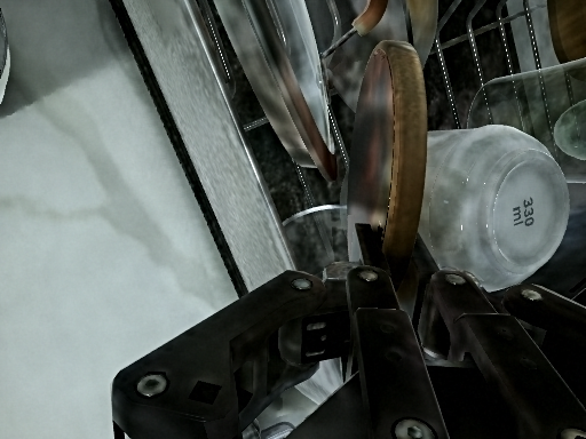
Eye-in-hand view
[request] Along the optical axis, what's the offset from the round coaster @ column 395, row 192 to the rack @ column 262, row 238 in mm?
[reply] About 56 mm
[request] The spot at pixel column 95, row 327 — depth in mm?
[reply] About 270 mm
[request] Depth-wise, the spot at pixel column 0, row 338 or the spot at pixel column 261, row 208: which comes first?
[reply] The spot at pixel column 261, row 208
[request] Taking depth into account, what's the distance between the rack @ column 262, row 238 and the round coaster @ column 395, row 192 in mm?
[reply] About 72 mm
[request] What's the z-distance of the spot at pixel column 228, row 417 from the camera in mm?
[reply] About 80 mm
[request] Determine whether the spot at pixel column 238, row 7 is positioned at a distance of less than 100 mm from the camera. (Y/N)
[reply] N
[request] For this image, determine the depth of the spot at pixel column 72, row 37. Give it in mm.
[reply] About 252 mm
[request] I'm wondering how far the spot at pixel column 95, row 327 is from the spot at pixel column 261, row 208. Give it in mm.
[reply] About 153 mm
